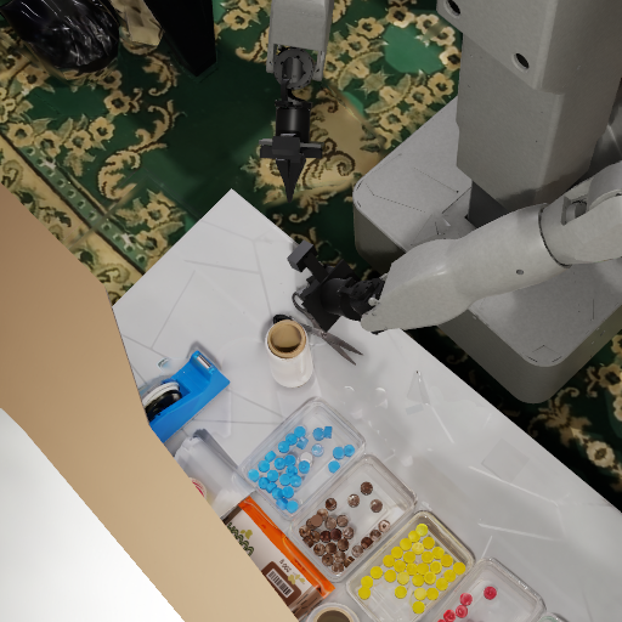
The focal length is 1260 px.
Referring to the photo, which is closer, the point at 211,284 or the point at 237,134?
the point at 211,284

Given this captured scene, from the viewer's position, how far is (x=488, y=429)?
79.69 inches

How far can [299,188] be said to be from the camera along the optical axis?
2600mm

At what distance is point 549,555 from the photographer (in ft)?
6.354

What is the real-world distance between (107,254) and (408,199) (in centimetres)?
65.7

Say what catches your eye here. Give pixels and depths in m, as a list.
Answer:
- black handled scissors (315,331): 2.104 m

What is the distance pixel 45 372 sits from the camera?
4.240 ft

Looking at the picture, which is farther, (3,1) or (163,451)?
(3,1)

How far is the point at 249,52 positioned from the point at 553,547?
1.326 meters

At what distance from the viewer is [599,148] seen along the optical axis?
83.17 inches

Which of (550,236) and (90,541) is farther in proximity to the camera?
(550,236)

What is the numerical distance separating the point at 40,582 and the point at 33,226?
722 millimetres

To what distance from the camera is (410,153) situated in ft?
7.642

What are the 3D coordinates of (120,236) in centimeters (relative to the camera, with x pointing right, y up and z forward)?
(-38.9, 15.3, 257.9)

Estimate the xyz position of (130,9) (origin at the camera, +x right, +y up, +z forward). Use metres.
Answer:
(-0.394, 0.659, 2.753)

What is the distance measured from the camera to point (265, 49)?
9.010 feet

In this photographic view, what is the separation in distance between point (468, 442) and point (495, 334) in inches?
9.71

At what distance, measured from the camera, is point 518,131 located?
1.860 metres
